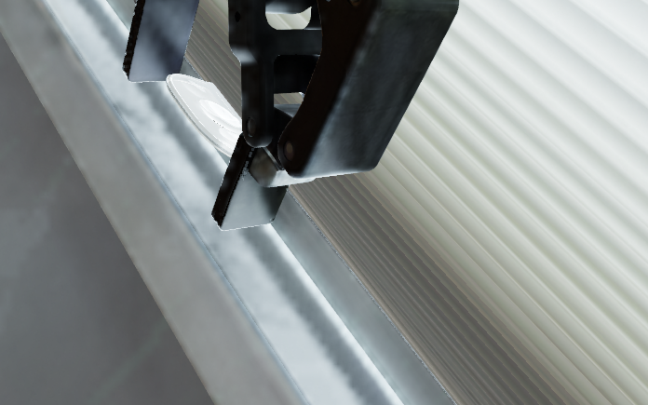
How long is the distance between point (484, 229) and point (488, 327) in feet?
0.115

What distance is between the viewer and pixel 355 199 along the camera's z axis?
0.885ft

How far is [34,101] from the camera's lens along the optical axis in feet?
1.269

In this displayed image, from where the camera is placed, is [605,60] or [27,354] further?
[27,354]

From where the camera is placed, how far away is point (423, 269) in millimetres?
243

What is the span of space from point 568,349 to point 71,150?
0.198 metres

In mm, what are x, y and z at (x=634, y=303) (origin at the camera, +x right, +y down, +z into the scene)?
(83, 27, 205)

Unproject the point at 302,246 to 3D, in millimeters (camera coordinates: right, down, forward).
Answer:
(-8, 15, 262)

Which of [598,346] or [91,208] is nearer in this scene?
[598,346]

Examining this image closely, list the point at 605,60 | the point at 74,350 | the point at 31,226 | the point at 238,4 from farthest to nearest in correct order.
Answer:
the point at 31,226 > the point at 74,350 > the point at 605,60 > the point at 238,4

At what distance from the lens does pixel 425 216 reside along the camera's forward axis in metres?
0.257

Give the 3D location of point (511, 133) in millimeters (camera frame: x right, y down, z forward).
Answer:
(59, -22, 245)

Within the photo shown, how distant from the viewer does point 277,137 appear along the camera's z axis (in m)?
0.218

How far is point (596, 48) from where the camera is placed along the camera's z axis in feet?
0.771

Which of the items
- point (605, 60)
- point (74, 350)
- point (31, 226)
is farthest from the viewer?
point (31, 226)

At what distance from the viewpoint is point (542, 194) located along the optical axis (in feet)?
0.771

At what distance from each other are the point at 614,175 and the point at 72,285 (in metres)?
0.235

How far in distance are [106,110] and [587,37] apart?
17.4 cm

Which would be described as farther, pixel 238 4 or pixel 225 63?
pixel 225 63

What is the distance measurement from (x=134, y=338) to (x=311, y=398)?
118 mm

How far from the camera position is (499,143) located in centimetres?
23.5

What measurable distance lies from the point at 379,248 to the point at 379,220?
11 mm

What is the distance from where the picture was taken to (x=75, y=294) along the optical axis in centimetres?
33.6
